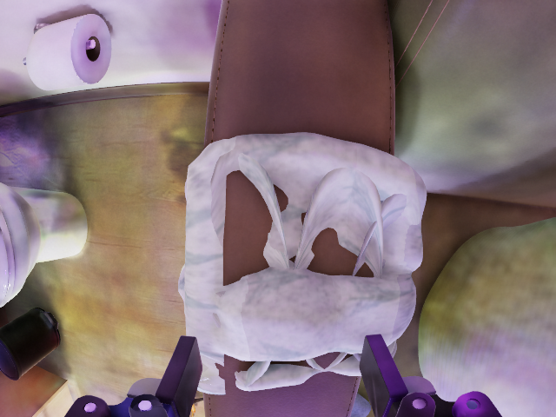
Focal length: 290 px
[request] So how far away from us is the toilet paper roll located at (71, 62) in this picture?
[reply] Roughly 29.4 cm
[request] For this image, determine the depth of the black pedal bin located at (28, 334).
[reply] Roughly 72.3 cm
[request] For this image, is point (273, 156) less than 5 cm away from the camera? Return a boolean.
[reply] False
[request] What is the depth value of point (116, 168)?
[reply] Roughly 83.1 cm
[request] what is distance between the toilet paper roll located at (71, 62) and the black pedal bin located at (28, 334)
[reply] Roughly 105.2 cm
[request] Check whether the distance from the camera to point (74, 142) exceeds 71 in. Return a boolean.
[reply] False
